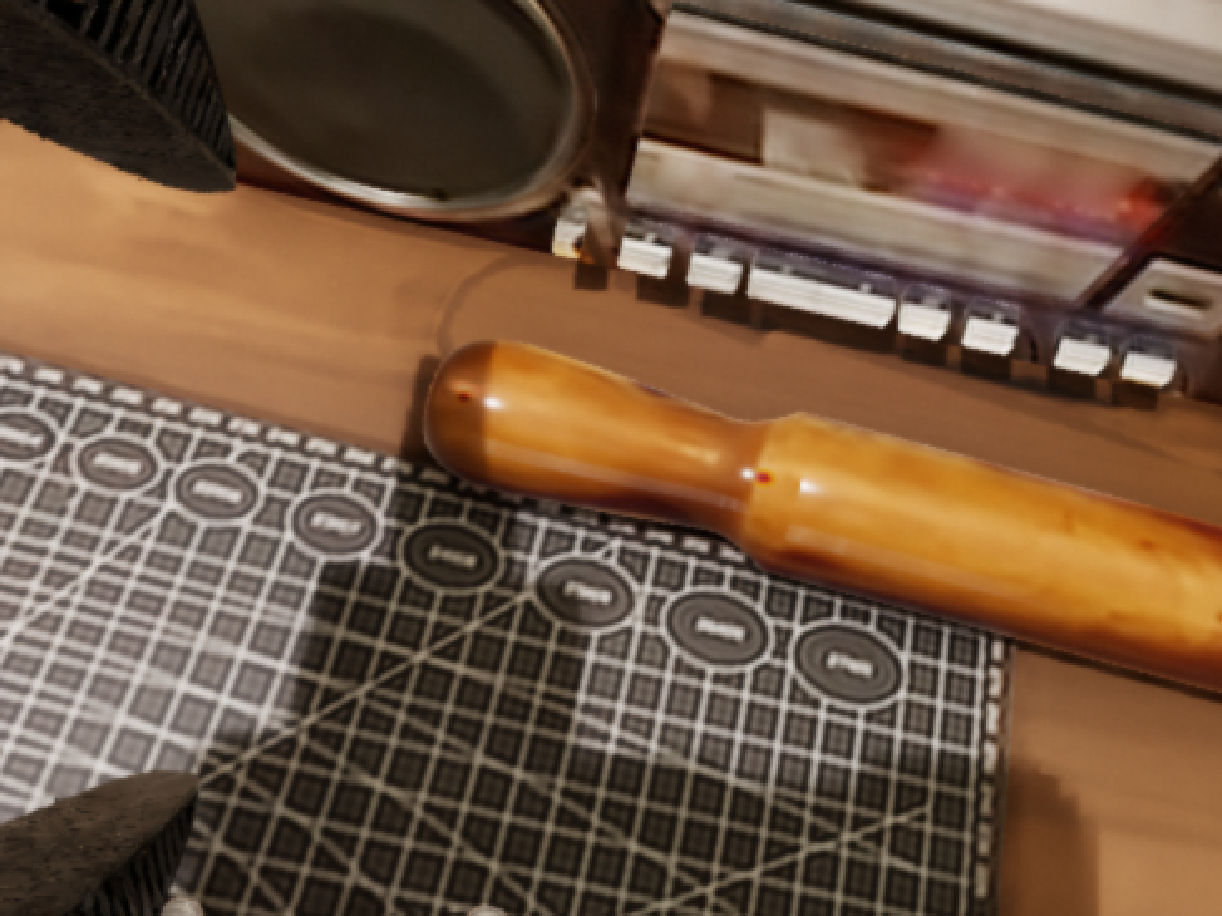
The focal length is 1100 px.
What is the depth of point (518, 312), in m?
0.313
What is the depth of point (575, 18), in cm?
23.7
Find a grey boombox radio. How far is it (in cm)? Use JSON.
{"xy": [801, 76], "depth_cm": 23.7}
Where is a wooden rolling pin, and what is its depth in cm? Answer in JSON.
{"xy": [605, 432], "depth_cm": 26.2}
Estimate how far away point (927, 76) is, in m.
0.232
